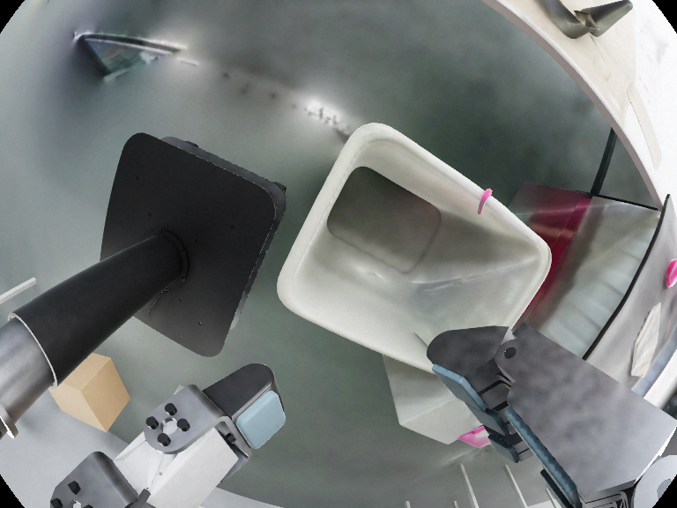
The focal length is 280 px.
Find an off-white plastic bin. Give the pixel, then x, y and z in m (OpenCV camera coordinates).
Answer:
[438,244], at (0.415, -0.038, 1.105)

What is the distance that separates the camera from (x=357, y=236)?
1.16 metres

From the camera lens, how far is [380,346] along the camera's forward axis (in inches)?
24.97

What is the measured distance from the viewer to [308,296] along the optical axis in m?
0.66

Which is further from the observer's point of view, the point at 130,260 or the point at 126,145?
the point at 126,145

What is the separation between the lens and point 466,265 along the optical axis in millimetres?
895

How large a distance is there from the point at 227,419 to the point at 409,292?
1025 mm

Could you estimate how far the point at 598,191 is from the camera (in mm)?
923

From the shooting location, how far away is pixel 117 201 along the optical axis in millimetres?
693

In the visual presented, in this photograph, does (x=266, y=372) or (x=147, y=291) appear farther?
(x=147, y=291)

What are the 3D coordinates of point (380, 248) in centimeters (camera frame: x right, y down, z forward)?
(17.8, -2.4, 117.2)

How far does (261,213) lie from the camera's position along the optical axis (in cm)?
72.1

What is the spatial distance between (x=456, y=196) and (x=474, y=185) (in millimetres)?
176

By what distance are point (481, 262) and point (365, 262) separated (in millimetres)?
442

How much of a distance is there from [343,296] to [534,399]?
0.71 meters

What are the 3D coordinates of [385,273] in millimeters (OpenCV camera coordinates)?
(186, 78, 1087)

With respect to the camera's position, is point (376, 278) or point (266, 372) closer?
point (266, 372)

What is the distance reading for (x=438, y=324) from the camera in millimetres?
872
